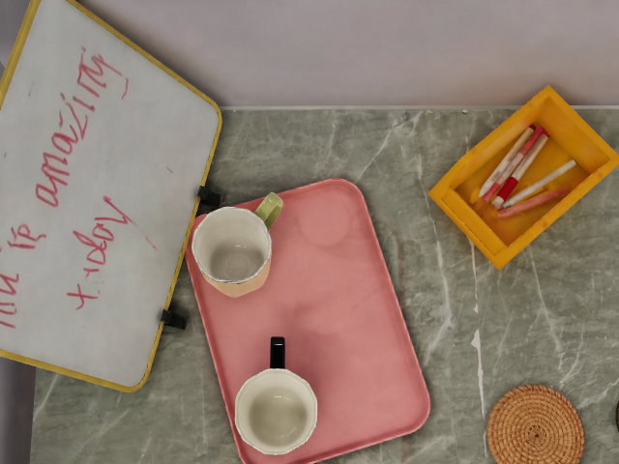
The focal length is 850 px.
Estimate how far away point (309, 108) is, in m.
1.070
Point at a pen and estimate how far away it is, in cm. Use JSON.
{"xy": [531, 141], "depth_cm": 103.5}
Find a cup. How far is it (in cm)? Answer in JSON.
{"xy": [275, 424], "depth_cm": 94.3}
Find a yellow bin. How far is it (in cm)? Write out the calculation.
Location: (579, 146)
Endpoints: (461, 230), (585, 121)
Size in the image = √((585 - 461)² + (230 - 121)²) = 165 px
True size ≈ 18.6 cm
Distance = focal length × true size / size in the image = 850 × 18.6 / 165 = 95.8 cm
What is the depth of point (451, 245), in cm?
101.3
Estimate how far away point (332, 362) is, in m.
0.972
